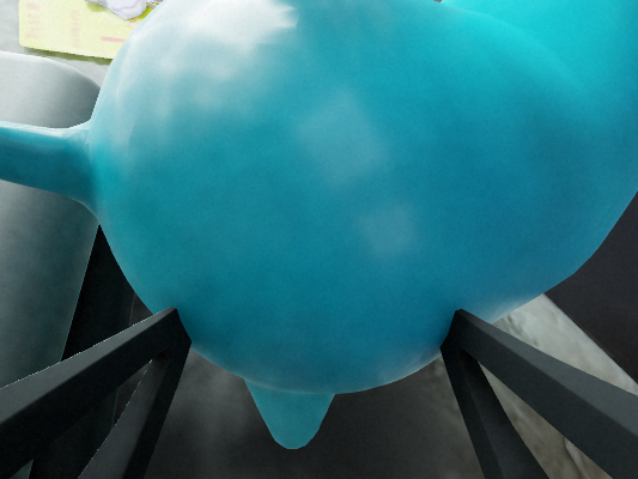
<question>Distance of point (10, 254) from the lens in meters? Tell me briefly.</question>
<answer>I'd estimate 0.135 meters.</answer>
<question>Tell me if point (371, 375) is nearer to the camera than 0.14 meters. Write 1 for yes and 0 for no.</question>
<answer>1</answer>
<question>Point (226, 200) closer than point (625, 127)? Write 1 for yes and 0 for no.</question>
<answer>1</answer>
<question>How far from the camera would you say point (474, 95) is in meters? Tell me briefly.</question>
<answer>Approximately 0.079 meters.</answer>
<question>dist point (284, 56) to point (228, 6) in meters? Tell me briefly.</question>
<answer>roughly 0.028 meters</answer>
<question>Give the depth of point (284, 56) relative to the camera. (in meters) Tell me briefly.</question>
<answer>Around 0.063 meters.</answer>
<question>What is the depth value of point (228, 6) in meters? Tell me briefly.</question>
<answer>Somewhere near 0.072 meters.</answer>
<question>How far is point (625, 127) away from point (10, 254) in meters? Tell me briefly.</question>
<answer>About 0.340 meters.</answer>
